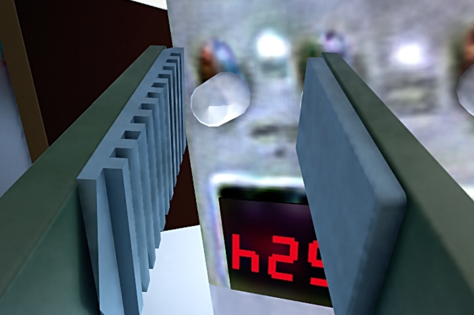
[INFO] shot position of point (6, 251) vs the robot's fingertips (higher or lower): Lower.
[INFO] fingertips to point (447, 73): 53 mm.
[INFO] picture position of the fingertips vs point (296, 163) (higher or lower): Higher.
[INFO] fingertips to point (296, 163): 39 mm.
